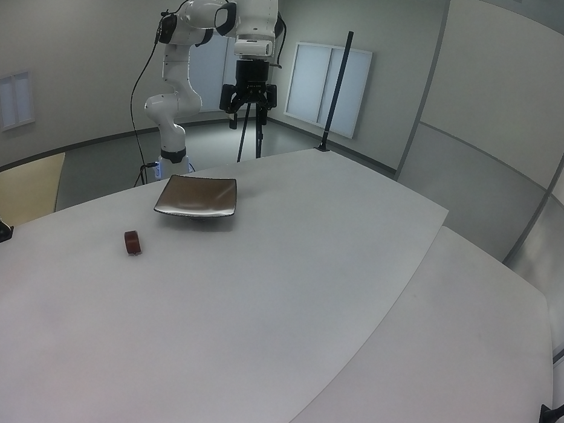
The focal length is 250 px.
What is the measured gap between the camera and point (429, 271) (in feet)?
2.128

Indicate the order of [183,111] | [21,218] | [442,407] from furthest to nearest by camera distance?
[183,111] > [21,218] > [442,407]

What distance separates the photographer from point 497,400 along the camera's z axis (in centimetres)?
29.5

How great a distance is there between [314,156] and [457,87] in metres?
1.010

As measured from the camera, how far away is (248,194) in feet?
2.763

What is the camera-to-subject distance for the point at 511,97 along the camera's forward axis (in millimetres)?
931

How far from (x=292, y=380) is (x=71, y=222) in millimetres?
694

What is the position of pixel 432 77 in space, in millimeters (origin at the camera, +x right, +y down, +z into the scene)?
(928, -828, 1232)

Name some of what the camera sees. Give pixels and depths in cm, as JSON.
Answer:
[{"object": "square plate", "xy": [202, 199], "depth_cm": 72.6}]

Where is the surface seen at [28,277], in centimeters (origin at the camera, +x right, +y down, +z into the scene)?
(-58.9, 14.9, 36.6)

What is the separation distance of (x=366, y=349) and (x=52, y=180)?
51.81 inches

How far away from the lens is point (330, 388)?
13.68 inches

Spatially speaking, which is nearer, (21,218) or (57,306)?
(57,306)

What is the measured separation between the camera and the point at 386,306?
517mm

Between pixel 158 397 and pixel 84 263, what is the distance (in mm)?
362

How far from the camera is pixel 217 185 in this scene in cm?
76.0

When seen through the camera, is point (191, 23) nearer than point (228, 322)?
No

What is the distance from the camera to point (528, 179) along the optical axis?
99.3 cm
